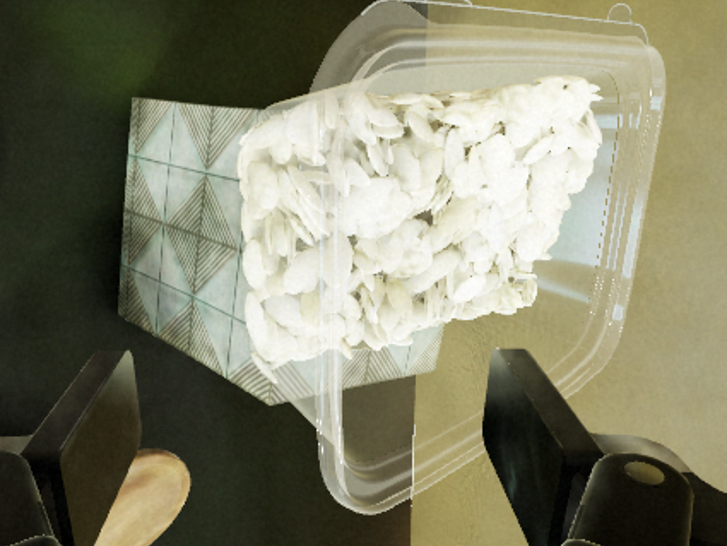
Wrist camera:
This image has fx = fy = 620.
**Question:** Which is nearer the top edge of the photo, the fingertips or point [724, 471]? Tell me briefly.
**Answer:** The fingertips are nearer the top of the photo than point [724, 471].

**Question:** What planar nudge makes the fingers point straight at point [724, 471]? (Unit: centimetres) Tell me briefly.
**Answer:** Roughly 24.8cm to the right and 16.4cm down.

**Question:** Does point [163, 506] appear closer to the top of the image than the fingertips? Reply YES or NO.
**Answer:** NO.

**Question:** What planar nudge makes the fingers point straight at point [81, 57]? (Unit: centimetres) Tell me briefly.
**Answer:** Roughly 10.5cm to the left and 6.4cm up.

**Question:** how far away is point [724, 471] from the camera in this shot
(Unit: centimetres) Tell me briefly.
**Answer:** Estimated at 37.4cm.

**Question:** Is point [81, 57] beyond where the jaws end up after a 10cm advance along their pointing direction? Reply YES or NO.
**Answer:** YES

